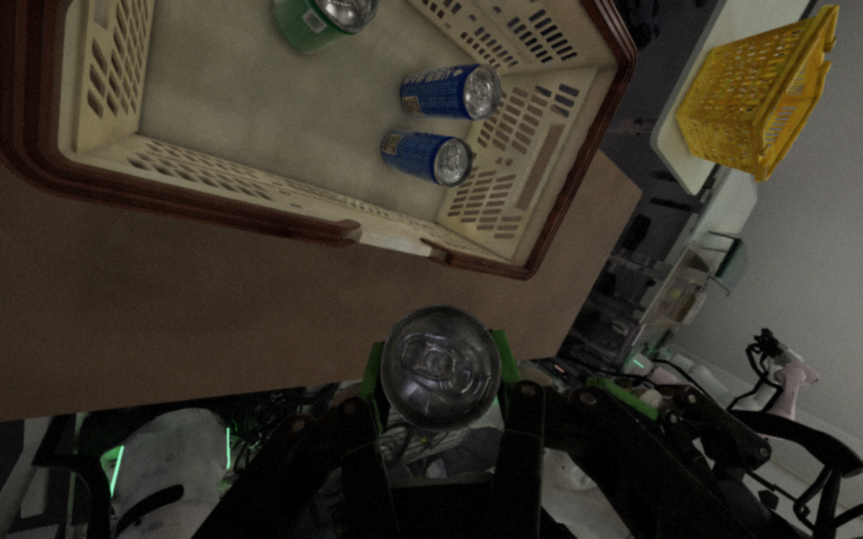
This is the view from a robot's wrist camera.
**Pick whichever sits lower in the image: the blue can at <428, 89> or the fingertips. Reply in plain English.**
The fingertips are lower in the image.

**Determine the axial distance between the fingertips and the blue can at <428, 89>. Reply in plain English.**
The approach depth from the fingertips to the blue can at <428, 89> is about 9.9 inches.

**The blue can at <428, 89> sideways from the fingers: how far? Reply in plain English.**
The left/right displacement of the blue can at <428, 89> relative to the tool tip is 0.3 inches to the left.

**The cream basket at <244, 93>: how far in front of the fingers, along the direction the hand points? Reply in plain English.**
The forward distance from the fingertips along the gripper's axis to the cream basket at <244, 93> is 8.4 inches.

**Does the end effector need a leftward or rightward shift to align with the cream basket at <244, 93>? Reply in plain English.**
The side of the gripper that the cream basket at <244, 93> is on is the left.

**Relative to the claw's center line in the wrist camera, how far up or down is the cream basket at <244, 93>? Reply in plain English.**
In the wrist camera image, the vertical offset of the cream basket at <244, 93> from the gripper's pointing line is 5.8 inches up.

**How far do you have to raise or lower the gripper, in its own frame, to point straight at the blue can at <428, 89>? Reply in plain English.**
The up/down offset of the blue can at <428, 89> from the tool axis, in the gripper frame, is 6.1 inches up.

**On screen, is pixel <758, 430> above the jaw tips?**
No.

